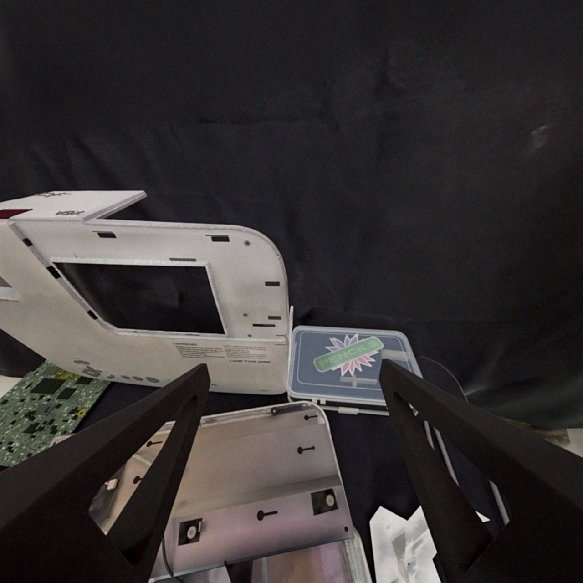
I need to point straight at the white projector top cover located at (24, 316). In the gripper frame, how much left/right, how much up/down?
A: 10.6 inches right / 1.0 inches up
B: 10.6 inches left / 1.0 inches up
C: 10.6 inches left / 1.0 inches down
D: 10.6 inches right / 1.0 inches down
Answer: C
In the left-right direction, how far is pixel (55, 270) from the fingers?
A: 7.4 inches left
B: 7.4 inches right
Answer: A
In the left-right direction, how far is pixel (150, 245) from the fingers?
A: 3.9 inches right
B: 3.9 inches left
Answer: B
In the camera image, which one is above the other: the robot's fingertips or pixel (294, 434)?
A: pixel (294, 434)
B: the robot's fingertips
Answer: B
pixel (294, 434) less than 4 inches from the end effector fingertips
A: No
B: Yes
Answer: A
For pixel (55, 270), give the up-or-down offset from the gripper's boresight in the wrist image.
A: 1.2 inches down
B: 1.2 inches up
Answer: B
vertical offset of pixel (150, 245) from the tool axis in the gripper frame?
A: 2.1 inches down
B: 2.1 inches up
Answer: B
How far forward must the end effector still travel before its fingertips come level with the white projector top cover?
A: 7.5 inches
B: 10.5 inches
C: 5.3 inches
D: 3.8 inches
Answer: D
